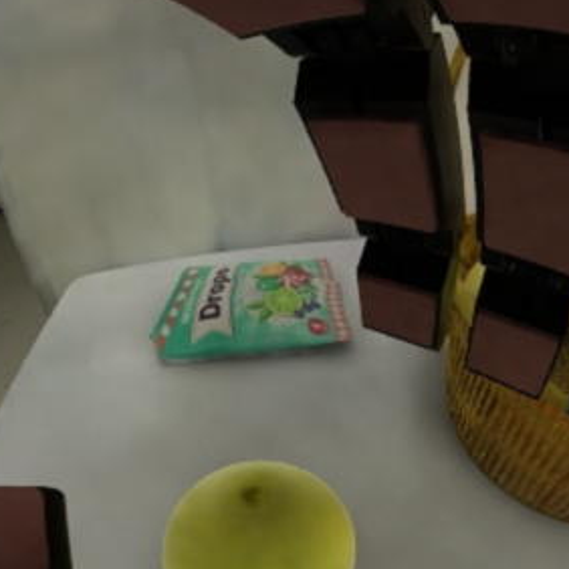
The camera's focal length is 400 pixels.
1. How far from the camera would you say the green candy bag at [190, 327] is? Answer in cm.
It's roughly 29.3 centimeters from the lens.
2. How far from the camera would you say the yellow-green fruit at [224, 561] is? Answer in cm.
It's roughly 9.2 centimeters from the lens.
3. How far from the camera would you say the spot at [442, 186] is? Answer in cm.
It's roughly 7.8 centimeters from the lens.
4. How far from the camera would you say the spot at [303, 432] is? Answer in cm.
It's roughly 22.3 centimeters from the lens.
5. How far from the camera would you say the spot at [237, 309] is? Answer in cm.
It's roughly 30.2 centimeters from the lens.
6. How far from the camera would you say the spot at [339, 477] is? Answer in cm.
It's roughly 19.4 centimeters from the lens.
